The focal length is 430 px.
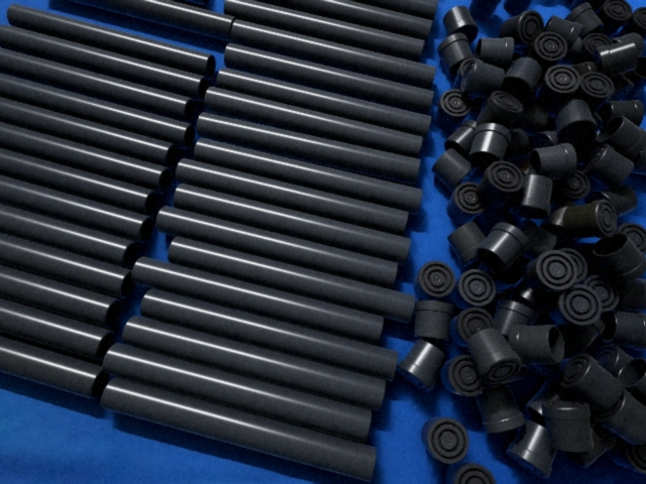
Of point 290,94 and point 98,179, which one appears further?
point 290,94

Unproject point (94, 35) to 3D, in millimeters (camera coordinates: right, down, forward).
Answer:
(-235, -213, 451)

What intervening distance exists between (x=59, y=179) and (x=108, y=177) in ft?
0.134

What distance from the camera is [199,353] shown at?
0.352m

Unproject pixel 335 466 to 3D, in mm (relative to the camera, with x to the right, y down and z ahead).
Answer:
(10, 172, 327)

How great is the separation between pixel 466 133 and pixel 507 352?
211mm

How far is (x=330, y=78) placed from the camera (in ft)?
1.433

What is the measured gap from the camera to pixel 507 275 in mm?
388

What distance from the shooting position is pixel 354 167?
0.414 meters

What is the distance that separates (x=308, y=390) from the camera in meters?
0.348

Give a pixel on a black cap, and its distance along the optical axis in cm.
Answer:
(460,104), 42.0 cm

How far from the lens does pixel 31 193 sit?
39.4cm

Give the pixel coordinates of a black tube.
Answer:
[43, 170]

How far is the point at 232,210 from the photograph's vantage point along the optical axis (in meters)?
0.391

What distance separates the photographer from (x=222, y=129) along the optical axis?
41.7cm

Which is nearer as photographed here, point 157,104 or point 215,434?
point 215,434

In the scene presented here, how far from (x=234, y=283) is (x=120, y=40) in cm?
28.7

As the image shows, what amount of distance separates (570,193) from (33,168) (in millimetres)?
495

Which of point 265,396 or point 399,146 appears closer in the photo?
point 265,396
